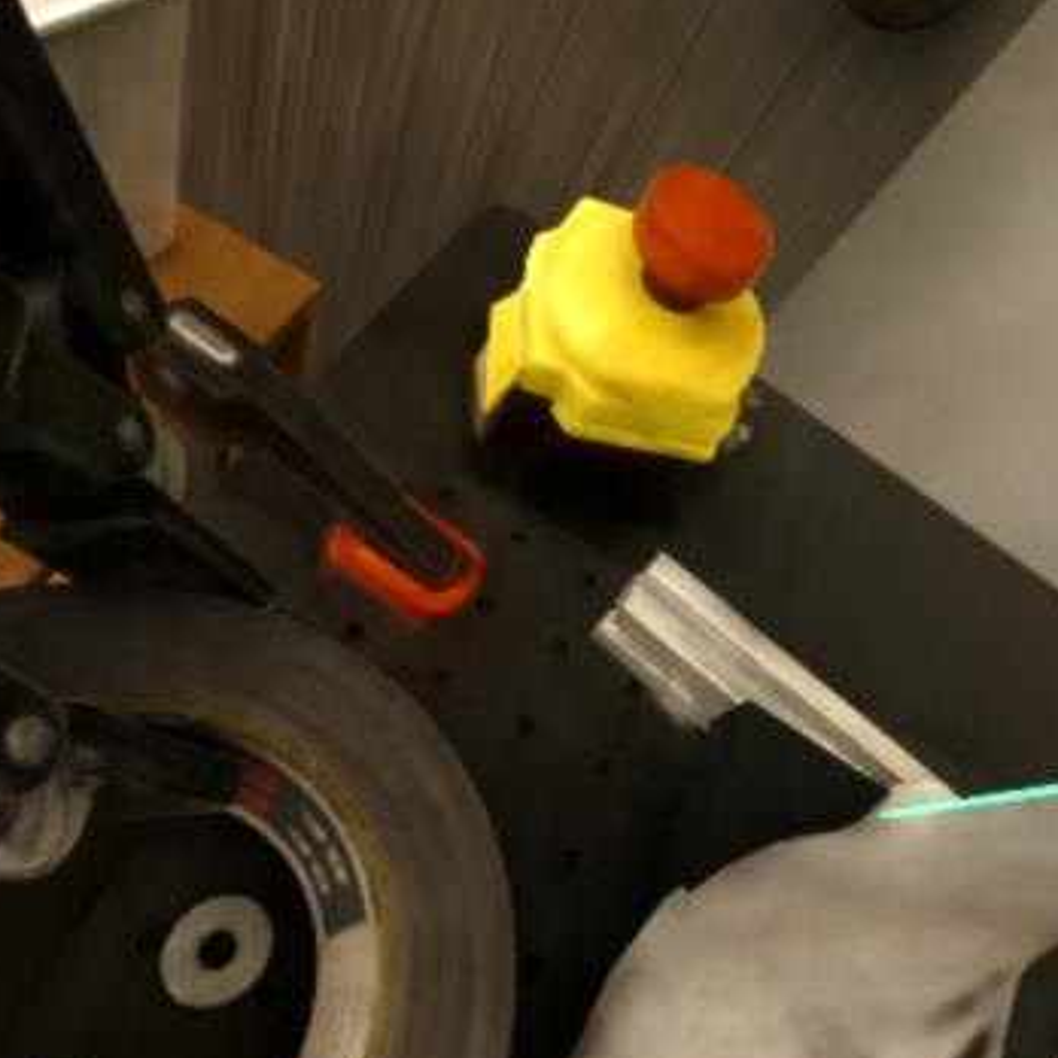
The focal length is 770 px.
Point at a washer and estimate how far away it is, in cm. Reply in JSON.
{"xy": [202, 980], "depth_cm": 14.8}
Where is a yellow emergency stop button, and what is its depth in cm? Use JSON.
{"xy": [618, 393], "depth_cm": 22.0}
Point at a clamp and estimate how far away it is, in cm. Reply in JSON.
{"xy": [202, 396], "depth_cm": 18.2}
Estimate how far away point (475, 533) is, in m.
0.229
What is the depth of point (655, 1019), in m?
0.136
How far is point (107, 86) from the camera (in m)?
0.306
